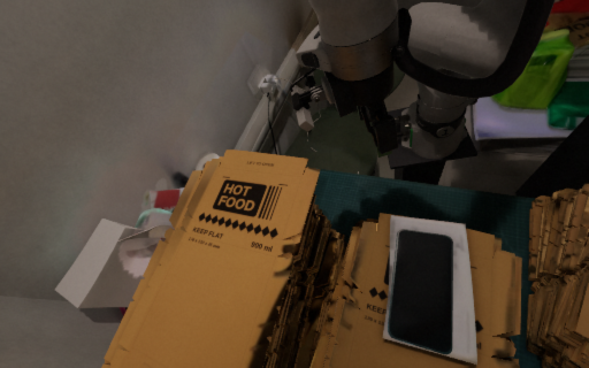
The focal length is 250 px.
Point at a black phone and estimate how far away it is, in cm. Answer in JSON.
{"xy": [420, 260], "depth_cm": 39.0}
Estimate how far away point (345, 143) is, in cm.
119.6
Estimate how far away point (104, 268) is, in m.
0.540
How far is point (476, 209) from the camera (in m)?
0.658
